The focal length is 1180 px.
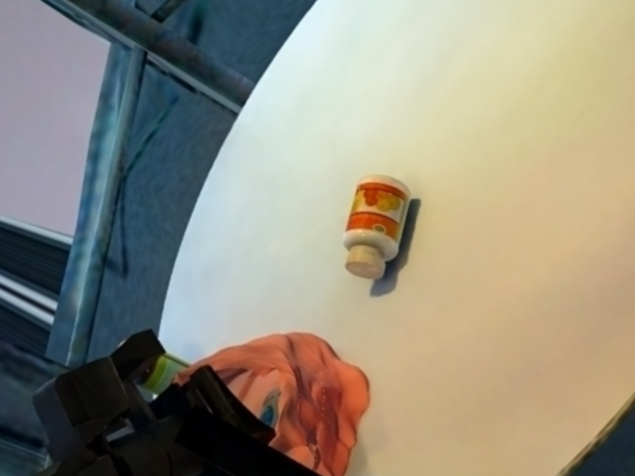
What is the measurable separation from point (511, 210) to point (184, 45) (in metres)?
1.534

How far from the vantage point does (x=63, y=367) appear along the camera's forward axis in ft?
6.427

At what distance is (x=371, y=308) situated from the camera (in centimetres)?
118.7

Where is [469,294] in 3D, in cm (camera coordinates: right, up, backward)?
(13.9, -5.1, -107.8)

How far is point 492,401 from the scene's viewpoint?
3.247 ft

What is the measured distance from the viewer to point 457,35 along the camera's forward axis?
1298 millimetres

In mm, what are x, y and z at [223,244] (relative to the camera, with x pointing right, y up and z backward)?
(-119, -8, -1507)

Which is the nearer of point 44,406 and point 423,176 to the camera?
point 44,406

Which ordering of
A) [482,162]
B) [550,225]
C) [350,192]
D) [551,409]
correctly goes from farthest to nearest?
[350,192] > [482,162] > [550,225] > [551,409]

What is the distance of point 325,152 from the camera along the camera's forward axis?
4.623 feet

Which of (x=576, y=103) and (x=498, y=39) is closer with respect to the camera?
(x=576, y=103)

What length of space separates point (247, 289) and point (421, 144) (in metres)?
0.294

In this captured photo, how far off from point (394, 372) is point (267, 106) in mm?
588

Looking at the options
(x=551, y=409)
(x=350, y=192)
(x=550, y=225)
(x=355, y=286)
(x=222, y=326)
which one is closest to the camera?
(x=551, y=409)

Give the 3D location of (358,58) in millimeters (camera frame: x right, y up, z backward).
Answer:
(50, 221, -1453)

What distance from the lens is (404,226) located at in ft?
3.967

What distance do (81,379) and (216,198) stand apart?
2.118ft

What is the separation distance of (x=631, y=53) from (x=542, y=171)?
0.132 metres

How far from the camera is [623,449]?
223.2cm

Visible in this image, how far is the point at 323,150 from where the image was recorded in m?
1.415

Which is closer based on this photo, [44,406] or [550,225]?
[44,406]

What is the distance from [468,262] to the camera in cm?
110.0

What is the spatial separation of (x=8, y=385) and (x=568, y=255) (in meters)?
1.164
